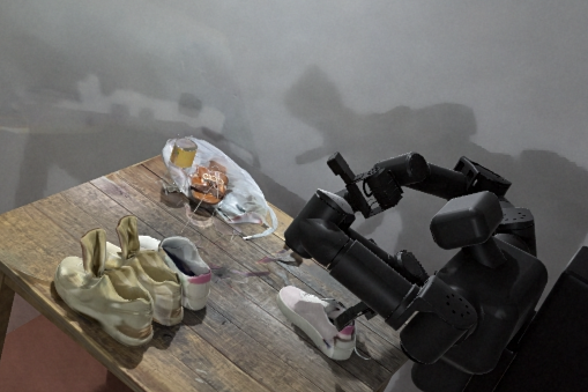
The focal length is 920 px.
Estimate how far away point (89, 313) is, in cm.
208.7
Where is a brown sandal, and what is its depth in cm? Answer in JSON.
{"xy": [201, 180], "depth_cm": 260.0}
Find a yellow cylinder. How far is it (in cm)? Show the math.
Location: (176, 176)
Endpoints: (170, 191), (189, 135)
Size in pixels = √((189 - 170)² + (191 - 135)²) = 59 px
Actual size ≈ 16.8 cm
Distance from the camera = focal length · actual size / size in pixels = 920 · 16.8 / 59 = 262.0 cm
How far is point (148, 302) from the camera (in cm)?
202.9
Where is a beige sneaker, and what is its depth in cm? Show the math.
Location: (129, 298)
Endpoints: (80, 314), (136, 273)
Size in pixels = √((136 - 80)² + (314 - 273)²) = 69 px
Actual size ≈ 15.6 cm
Distance from the camera = focal length · actual size / size in pixels = 920 · 15.6 / 69 = 208.0 cm
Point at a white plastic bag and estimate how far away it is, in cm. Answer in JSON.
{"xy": [247, 204], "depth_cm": 259.4}
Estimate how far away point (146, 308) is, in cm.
203.0
